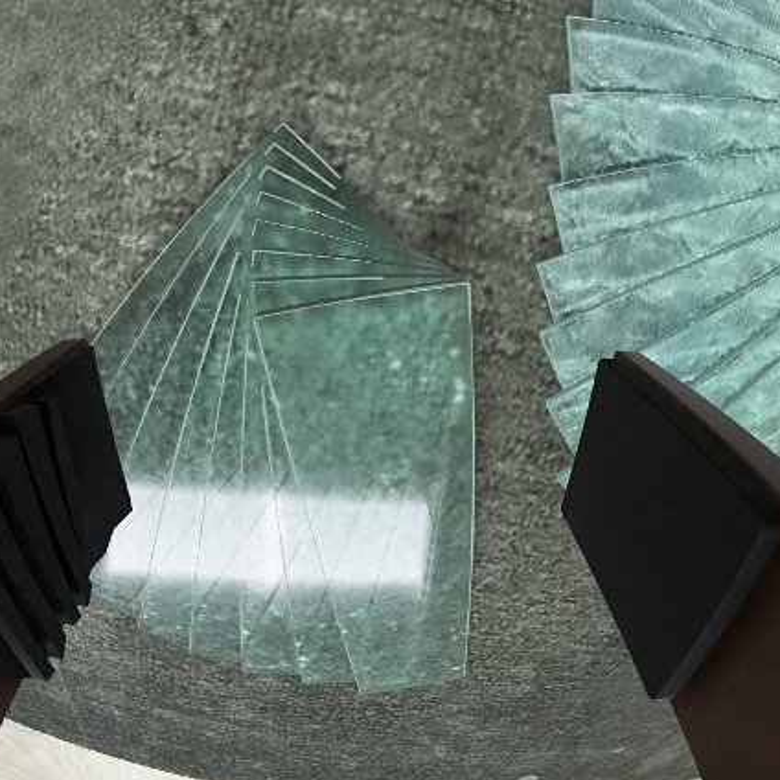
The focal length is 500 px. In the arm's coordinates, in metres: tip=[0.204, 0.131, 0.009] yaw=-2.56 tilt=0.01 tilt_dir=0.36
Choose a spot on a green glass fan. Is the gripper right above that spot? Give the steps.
Green glass fan: at (227, 446)
Spot straight below the gripper: (352, 358)
Error right in the picture ≈ -0.028 m
Error up in the picture ≈ -0.025 m
Picture right, in the arm's axes = (cos(yaw), sin(yaw)) = (cos(-2.56), sin(-2.56)) = (-0.836, -0.549)
Picture up, in the arm's axes = (-sin(yaw), cos(yaw)) = (0.549, -0.836)
Move = error right · picture right + error up · picture up = -0.028 · (-0.836, -0.549) + (-0.025) · (0.549, -0.836) = (0.010, 0.036) m
Goal = tip + move = (0.204, 0.131) + (0.010, 0.036) = (0.214, 0.167) m
Length of the move = √(0.010² + 0.036²) = 0.037 m
Lined up (within 0.02 m)? 0.037 ≥ 0.02, so no
